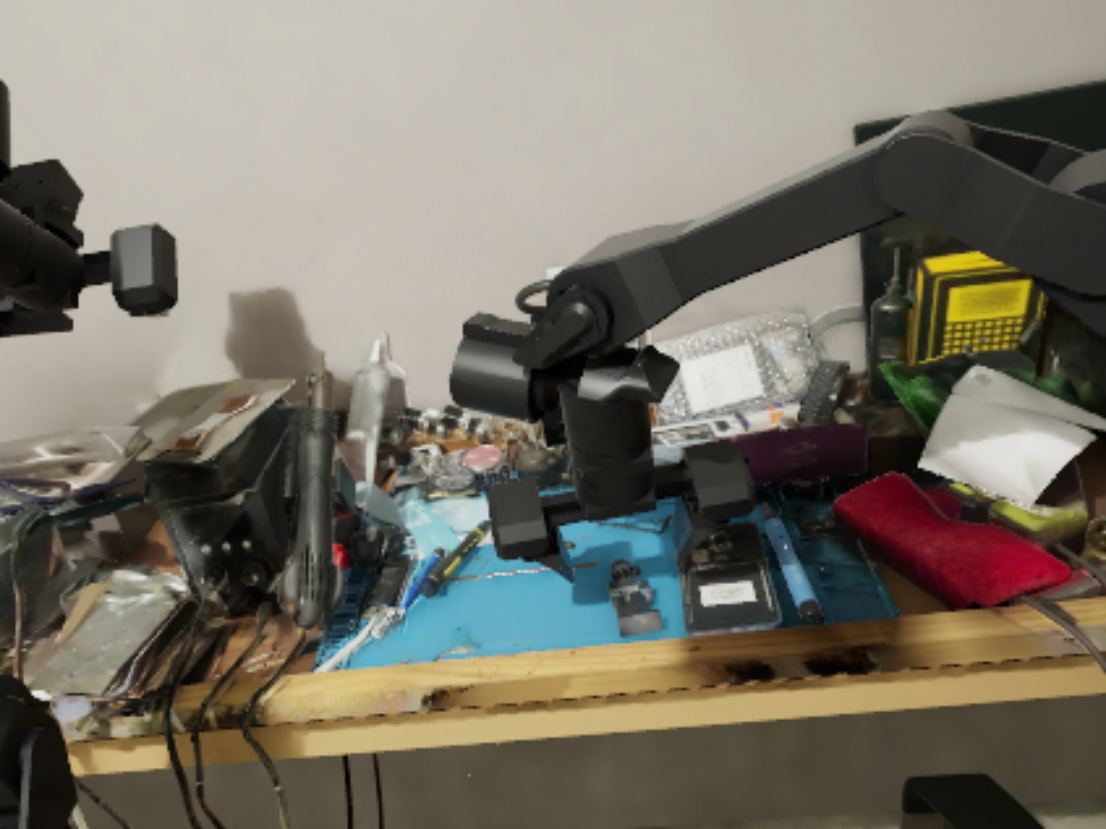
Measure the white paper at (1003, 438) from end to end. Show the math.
Actual size ≈ 10.1 cm
Edges: (941, 411), (1063, 465)
Size in the image = √((1063 - 941)² + (465 - 411)²) = 133 px
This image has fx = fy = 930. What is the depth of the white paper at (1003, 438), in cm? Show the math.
Distance = focal length × actual size / size in the image = 930 × 10.1 / 133 = 70.6 cm
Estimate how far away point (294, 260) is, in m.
0.980
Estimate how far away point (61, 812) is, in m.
0.578
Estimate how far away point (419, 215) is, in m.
0.944
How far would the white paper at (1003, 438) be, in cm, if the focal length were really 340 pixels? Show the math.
Distance = focal length × actual size / size in the image = 340 × 10.1 / 133 = 25.8 cm
